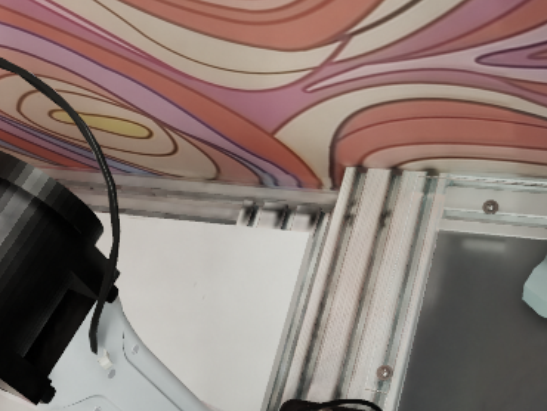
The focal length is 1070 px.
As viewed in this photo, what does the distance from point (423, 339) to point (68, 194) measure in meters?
0.42

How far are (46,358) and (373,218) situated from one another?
440 mm

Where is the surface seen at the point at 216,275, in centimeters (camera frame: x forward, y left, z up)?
(86.0, 4.6, -5.7)

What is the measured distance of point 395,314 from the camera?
801 mm

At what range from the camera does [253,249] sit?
2.830 feet

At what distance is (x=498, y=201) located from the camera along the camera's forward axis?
0.82 meters

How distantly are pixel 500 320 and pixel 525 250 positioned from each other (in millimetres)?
60

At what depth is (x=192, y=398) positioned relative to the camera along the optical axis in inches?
21.49

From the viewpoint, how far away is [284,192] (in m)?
0.95

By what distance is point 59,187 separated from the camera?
422 millimetres

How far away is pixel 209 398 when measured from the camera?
0.80 m

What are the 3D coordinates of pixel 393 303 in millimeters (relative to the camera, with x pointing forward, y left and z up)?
(804, -91, -74)

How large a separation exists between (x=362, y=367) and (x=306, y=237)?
0.405 ft

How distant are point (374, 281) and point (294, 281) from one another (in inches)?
2.46

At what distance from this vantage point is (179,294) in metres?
0.86

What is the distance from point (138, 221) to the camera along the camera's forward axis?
0.91 m

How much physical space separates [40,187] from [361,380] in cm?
41.5

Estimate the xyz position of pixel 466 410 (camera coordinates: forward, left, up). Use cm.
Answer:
(74.5, -13.6, -14.4)
